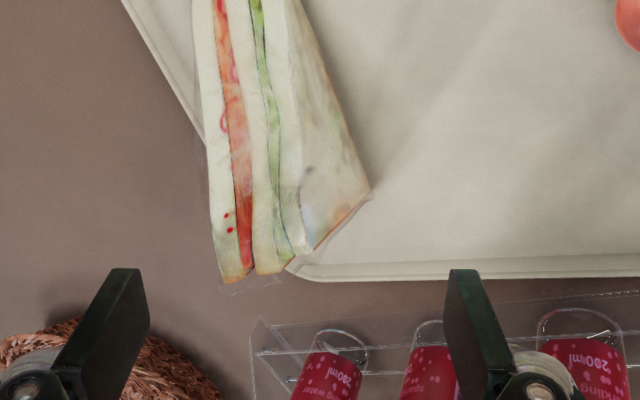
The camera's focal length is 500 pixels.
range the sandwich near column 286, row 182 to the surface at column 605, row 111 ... 0.15 m.
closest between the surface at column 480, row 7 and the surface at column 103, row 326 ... The surface at column 103, row 326.
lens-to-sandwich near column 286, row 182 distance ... 0.20 m.
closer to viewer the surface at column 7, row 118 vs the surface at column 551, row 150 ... The surface at column 551, row 150.
